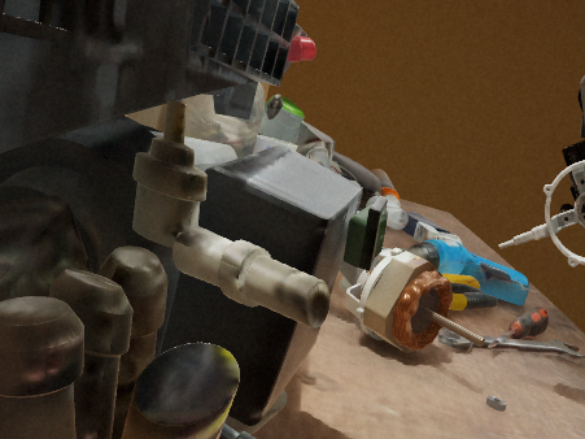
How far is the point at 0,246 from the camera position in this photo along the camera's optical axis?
0.655 ft

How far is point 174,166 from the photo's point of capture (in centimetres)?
24.8

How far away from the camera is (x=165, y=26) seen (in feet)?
0.773

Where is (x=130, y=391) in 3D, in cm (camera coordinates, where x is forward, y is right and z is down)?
(23.1, -5.8, 6.2)

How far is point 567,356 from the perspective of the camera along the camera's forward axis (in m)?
0.705

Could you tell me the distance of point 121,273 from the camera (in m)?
0.222

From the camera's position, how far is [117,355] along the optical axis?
20.2 centimetres

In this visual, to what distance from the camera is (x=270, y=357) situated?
300 millimetres

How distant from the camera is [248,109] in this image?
0.534 meters

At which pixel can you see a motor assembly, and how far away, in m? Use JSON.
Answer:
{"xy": [404, 301], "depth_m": 0.544}

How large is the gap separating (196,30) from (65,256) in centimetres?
10.6

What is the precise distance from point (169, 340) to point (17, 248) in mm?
127

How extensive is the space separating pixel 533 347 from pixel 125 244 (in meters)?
0.546

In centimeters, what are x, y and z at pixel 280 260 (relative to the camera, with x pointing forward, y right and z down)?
(28.9, -0.5, 1.8)

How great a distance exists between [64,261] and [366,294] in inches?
14.56
